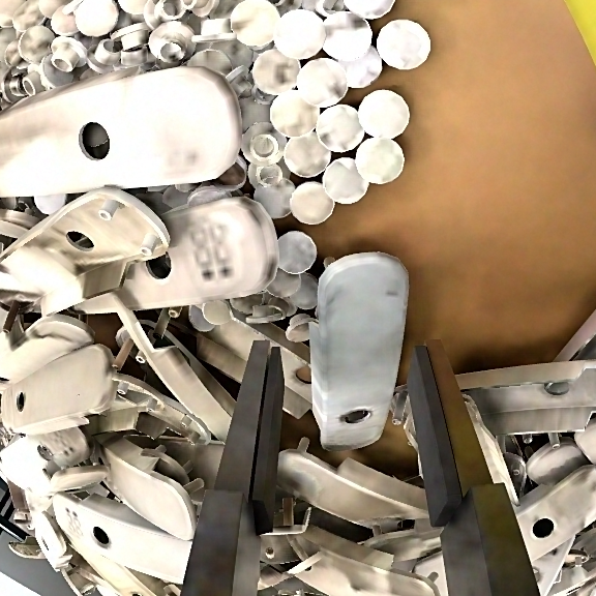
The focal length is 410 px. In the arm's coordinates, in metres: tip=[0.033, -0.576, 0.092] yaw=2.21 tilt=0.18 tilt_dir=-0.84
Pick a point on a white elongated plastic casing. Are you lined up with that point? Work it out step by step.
White elongated plastic casing: pixel (356, 381)
Going straight down, the gripper lands at: (351, 342)
Gap right in the image: about 0.002 m
Gap up in the image: about -0.016 m
Image right, in the arm's axes = (cos(yaw), sin(yaw)) = (cos(2.21), sin(2.21)) = (-0.597, 0.803)
Image up, in the arm's axes = (-sin(yaw), cos(yaw)) = (-0.803, -0.597)
Move = gap right * image right + gap up * image up = 0.002 * (-0.597, 0.803) + (-0.016) * (-0.803, -0.597) = (0.012, 0.011) m
New position = tip + move = (0.033, -0.576) + (0.012, 0.011) = (0.045, -0.565) m
Length of the move = sqrt(0.012^2 + 0.011^2) = 0.016 m
Lined up (within 0.02 m)? 0.016 < 0.02, so yes
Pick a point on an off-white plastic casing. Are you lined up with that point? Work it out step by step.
Off-white plastic casing: pixel (32, 278)
Going straight down, the gripper lands at: (351, 342)
Gap right in the image: about -0.104 m
Gap up in the image: about 0.014 m
Image right, in the arm's axes = (cos(yaw), sin(yaw)) = (cos(2.21), sin(2.21)) = (-0.597, 0.803)
Image up, in the arm's axes = (-sin(yaw), cos(yaw)) = (-0.803, -0.597)
Move = gap right * image right + gap up * image up = -0.104 * (-0.597, 0.803) + 0.014 * (-0.803, -0.597) = (0.051, -0.092) m
New position = tip + move = (0.033, -0.576) + (0.051, -0.092) = (0.084, -0.668) m
Length of the move = sqrt(0.051^2 + (-0.092)^2) = 0.105 m
Lined up (within 0.02 m)? 0.105 >= 0.02, so no
